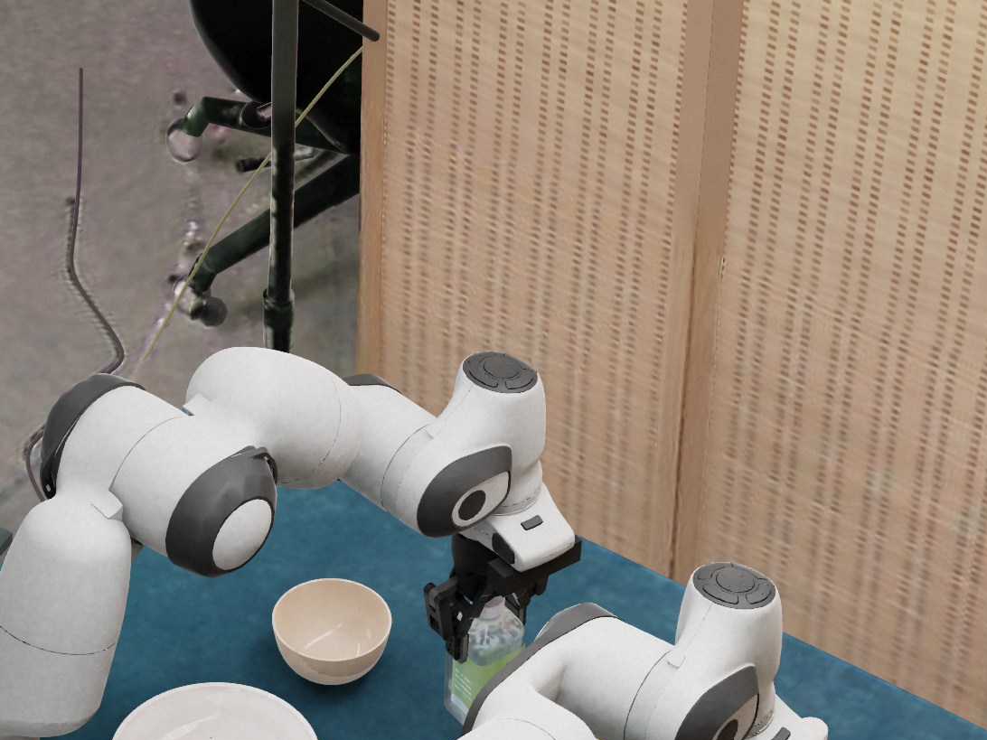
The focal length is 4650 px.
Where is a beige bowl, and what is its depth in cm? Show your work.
Position in the image: (328, 642)
Endpoints: (274, 631), (389, 631)
Apparent span = 389 - 274 = 115 px
Real span ~ 11.4 cm
Distance from the camera = focal length * real span / apparent span = 4650 * 11.4 / 115 = 461.0 cm
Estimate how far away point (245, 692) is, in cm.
452.3
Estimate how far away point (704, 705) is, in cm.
373.8
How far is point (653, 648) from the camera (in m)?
3.771
